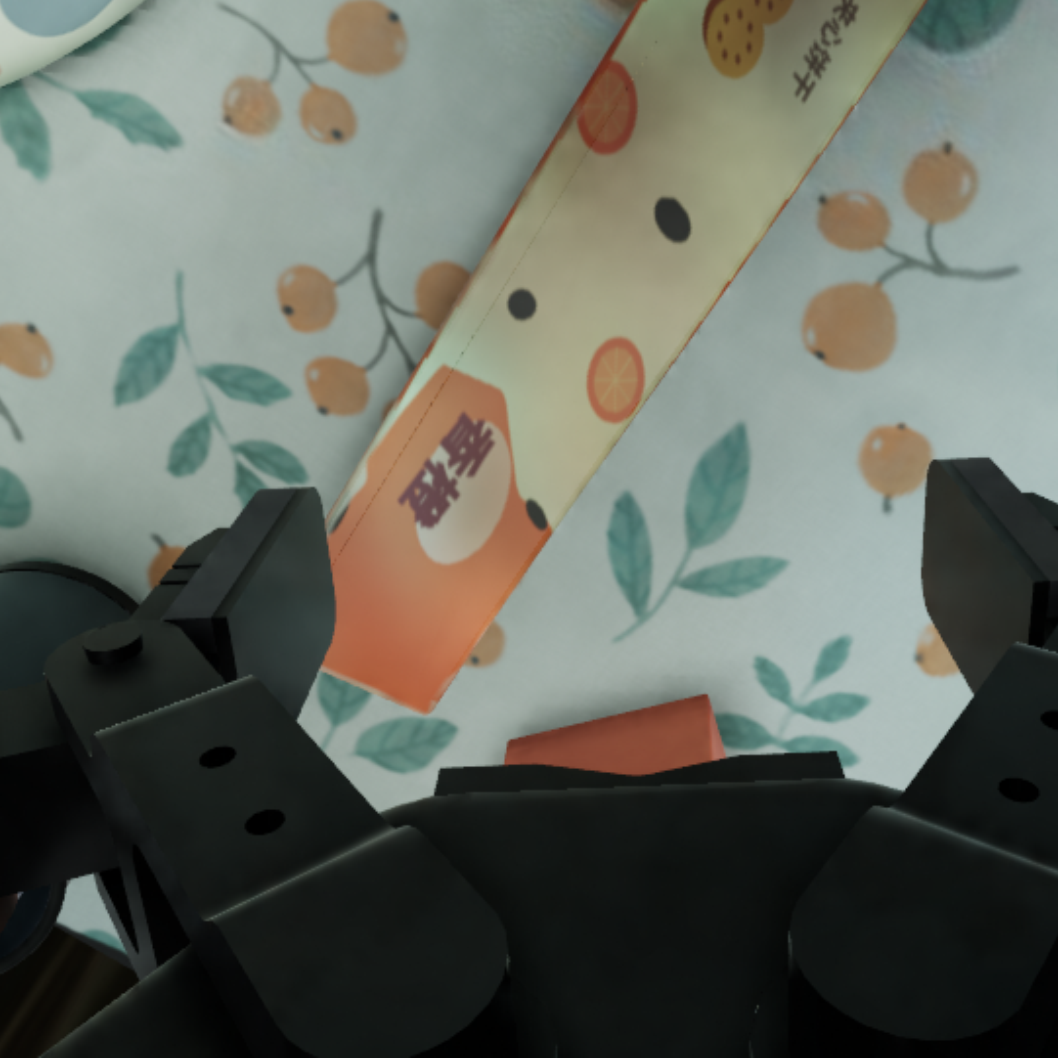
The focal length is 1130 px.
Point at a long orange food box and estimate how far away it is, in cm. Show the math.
Location: (648, 227)
Edge pixels: (502, 225), (684, 346)
Size in the image = sqrt((684 - 502)^2 + (346 - 225)^2) = 219 px
Actual size: about 4.9 cm
Distance = focal length * actual size / size in the image = 1130 * 4.9 / 219 = 25.3 cm
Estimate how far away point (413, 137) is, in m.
0.322
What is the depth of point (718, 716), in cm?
38.6
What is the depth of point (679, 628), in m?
0.375
